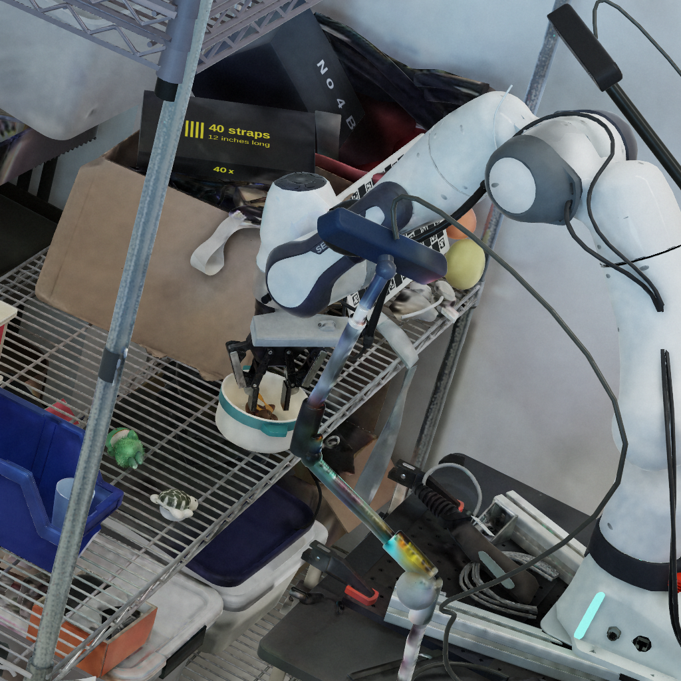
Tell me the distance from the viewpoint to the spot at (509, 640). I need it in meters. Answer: approximately 3.19 meters
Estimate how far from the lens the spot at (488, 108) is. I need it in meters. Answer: approximately 3.13 meters
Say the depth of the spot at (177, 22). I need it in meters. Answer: approximately 2.61 meters
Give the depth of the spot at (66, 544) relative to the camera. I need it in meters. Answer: approximately 2.94 meters
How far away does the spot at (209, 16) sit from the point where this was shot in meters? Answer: approximately 2.62 meters
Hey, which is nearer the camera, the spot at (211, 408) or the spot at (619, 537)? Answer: the spot at (619, 537)
